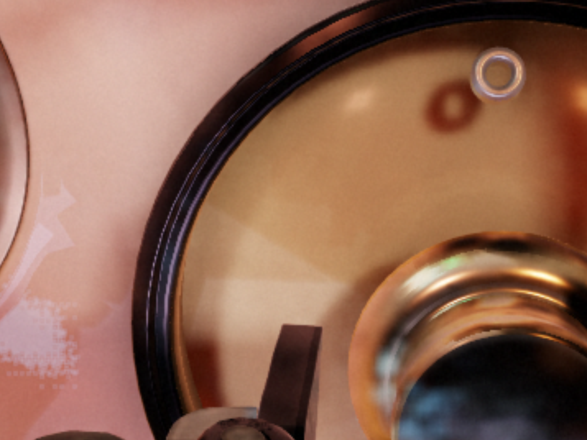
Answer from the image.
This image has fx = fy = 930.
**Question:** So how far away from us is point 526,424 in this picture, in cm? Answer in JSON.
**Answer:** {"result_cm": 15.7}

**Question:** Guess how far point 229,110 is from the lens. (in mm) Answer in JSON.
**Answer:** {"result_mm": 184}

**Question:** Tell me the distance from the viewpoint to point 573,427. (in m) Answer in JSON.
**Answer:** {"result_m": 0.157}

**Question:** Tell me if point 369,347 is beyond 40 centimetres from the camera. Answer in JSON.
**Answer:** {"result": false}

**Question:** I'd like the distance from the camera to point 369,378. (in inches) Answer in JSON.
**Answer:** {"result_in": 7.1}

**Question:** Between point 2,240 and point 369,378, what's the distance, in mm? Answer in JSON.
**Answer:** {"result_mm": 94}

